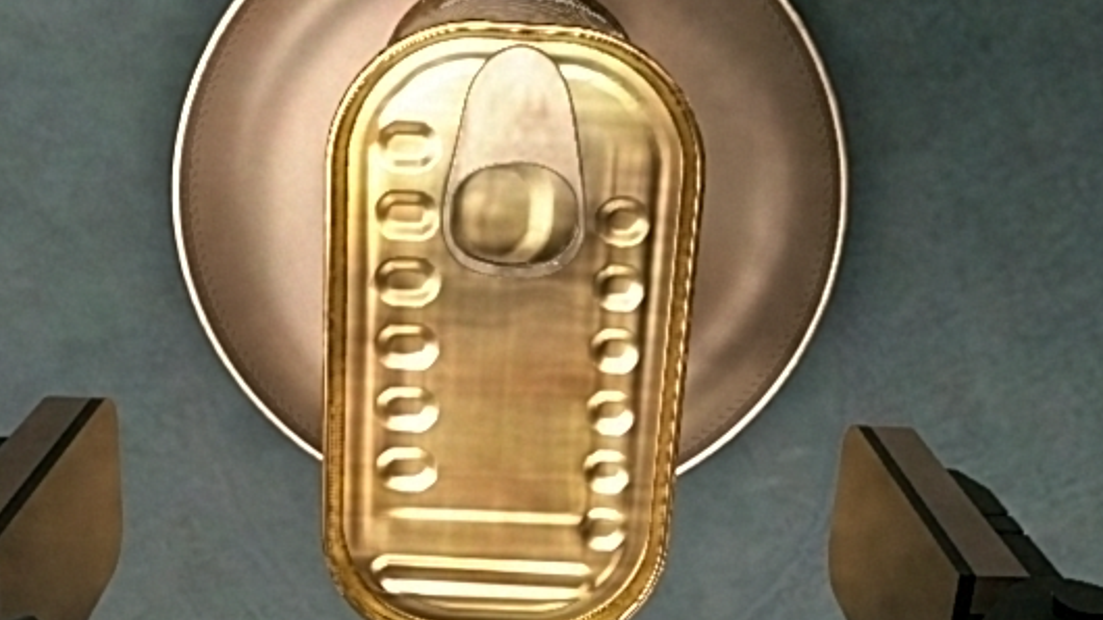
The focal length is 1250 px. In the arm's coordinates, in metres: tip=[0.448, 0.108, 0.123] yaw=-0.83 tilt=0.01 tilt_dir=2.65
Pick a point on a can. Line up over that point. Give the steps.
Can: at (542, 275)
Going straight down, the gripper lands at: (486, 363)
Error right in the picture ≈ 0.008 m
Error up in the picture ≈ 0.015 m
Picture right, in the arm's axes = (cos(yaw), sin(yaw)) = (cos(-0.83), sin(-0.83)) = (0.675, -0.738)
Picture up, in the arm's axes = (-sin(yaw), cos(yaw)) = (0.738, 0.675)
Move = error right · picture right + error up · picture up = 0.008 · (0.675, -0.738) + 0.015 · (0.738, 0.675) = (0.016, 0.004) m
Target = tip + move = (0.448, 0.108) + (0.016, 0.004) = (0.464, 0.112) m
Distance to move = √(0.016² + 0.004²) = 0.016 m
Lined up before the move (within 0.02 m)? 0.016 < 0.02, so yes
